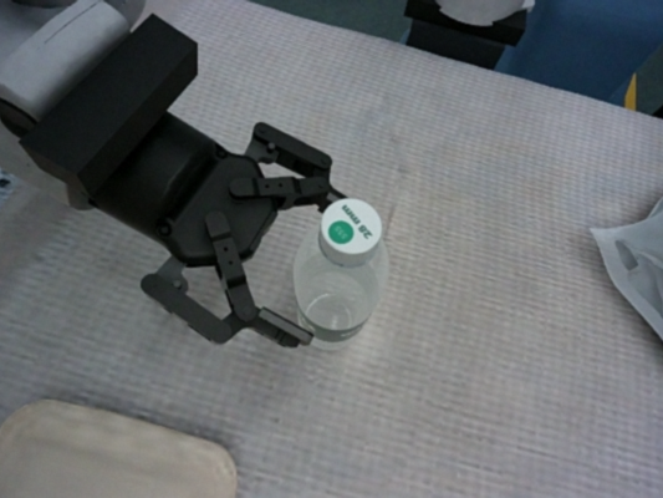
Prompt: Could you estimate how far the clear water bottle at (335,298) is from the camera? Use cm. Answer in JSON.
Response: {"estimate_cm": 22.4}

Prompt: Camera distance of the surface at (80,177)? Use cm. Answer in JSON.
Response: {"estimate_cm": 17.8}

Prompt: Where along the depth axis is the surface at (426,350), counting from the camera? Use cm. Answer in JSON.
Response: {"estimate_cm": 39.4}

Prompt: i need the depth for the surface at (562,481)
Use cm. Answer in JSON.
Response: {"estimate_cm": 35.6}

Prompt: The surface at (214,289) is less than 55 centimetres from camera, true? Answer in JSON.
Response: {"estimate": true}

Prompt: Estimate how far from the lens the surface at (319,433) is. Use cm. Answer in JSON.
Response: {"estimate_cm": 35.9}

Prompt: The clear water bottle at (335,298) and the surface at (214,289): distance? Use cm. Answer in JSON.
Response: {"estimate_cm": 21.4}

